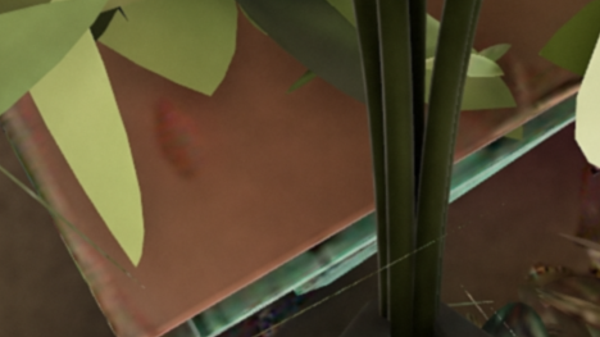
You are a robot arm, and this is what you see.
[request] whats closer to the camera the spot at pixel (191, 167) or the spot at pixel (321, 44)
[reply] spot at pixel (321, 44)
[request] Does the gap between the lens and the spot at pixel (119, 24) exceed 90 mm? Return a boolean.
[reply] True
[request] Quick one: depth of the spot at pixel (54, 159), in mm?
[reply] 184
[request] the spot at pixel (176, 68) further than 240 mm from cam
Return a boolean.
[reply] False
